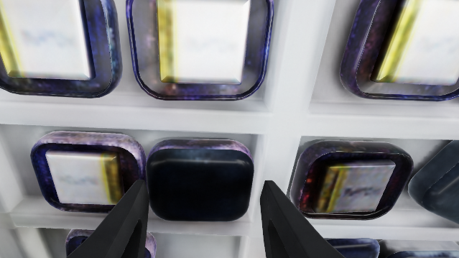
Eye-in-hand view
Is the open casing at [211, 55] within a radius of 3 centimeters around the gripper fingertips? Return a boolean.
false

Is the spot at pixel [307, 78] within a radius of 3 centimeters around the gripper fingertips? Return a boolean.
false

